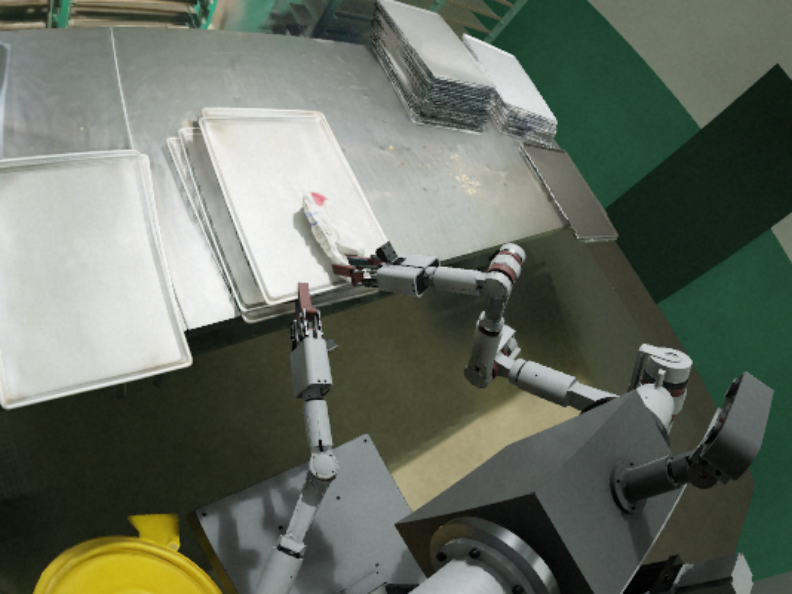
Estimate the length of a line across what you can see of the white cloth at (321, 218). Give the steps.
Physical size ≈ 15.4 cm
Opposite edges: (302, 194), (350, 254)
Apparent size = √((350 - 302)² + (254 - 194)²) = 77 px
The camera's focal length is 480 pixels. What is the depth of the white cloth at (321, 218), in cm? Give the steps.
Depth = focal length · physical size / apparent size = 480 · 15.4 / 77 = 96.0 cm
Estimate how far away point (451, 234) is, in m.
1.302
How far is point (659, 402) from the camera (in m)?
0.711
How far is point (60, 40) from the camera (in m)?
0.858
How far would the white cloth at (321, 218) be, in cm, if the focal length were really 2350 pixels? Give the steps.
Depth = focal length · physical size / apparent size = 2350 · 15.4 / 77 = 470.0 cm
